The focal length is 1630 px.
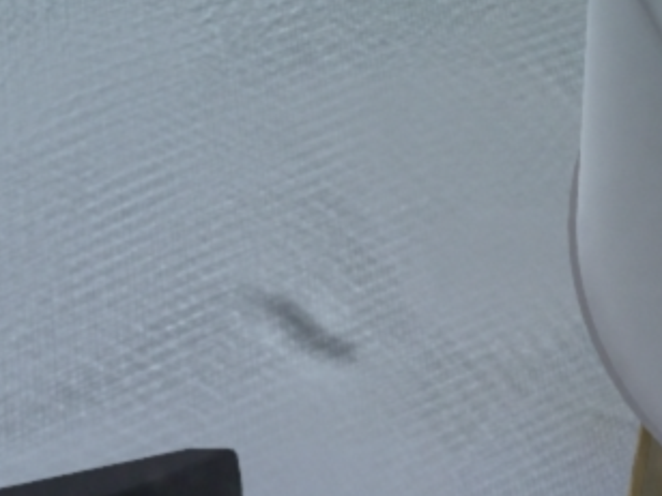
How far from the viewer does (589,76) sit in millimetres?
163

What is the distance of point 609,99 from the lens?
0.15 metres

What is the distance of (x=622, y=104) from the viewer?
146mm

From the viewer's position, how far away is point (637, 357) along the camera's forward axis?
19.0 cm
